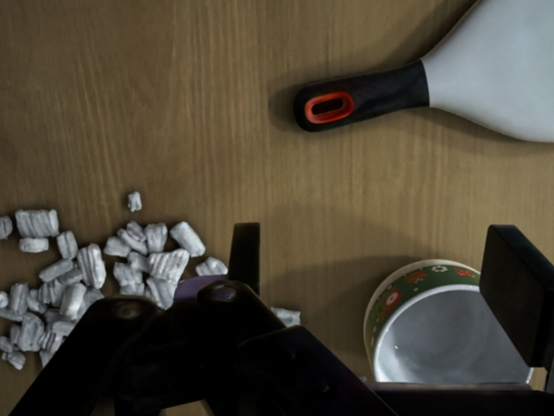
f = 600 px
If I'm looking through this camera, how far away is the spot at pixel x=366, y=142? around 49.1cm
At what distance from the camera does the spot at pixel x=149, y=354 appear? around 11.5cm
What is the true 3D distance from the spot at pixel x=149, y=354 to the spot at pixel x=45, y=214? around 41.4cm
